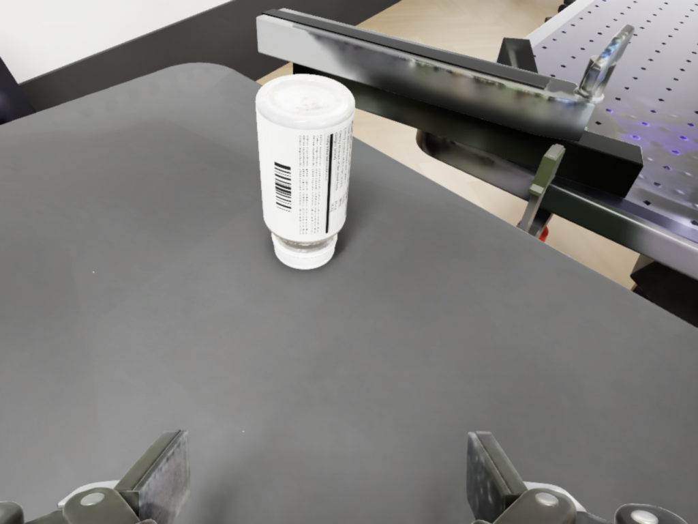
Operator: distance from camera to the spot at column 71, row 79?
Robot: About 1352 millimeters.
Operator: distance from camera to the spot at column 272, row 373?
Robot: About 266 millimeters.
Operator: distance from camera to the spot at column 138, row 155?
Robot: About 388 millimeters.
